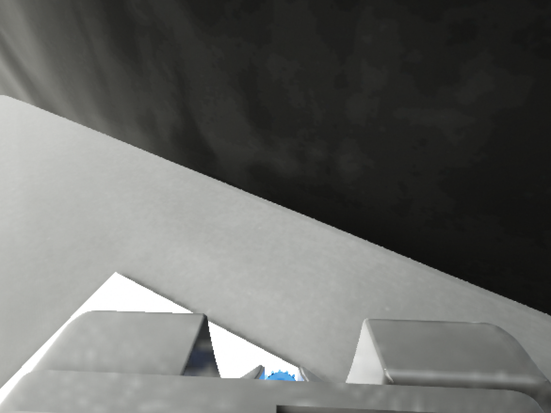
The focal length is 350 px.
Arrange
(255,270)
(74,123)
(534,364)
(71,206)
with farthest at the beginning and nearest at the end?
(74,123) → (71,206) → (255,270) → (534,364)

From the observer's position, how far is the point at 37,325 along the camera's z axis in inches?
9.88

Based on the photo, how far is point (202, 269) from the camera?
0.936ft

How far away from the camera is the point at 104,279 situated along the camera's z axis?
0.278 m

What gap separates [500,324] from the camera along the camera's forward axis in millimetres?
253

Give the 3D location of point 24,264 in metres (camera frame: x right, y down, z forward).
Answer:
(-0.210, 0.049, 0.288)

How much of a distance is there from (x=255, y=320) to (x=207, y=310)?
3.7 centimetres

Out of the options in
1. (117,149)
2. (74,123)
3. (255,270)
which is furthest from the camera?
(74,123)

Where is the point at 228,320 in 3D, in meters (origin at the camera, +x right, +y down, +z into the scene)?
(-0.034, 0.082, 0.254)

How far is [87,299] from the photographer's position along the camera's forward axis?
266 mm

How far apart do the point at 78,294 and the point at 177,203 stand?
116 mm

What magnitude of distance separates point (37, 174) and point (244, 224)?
9.49 inches

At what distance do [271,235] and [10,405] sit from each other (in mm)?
276

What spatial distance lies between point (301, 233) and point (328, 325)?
8.6cm

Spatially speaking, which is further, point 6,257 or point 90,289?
point 6,257

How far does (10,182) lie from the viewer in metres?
0.363

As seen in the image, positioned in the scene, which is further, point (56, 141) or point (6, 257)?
point (56, 141)

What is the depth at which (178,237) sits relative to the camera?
1.015 feet

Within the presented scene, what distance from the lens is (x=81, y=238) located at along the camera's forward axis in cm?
30.9

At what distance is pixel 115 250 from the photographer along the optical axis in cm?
29.9

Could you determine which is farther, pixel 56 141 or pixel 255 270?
pixel 56 141

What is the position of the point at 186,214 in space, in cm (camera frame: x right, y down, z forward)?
(-8.4, 0.7, 33.0)

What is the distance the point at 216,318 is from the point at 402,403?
23.3 cm
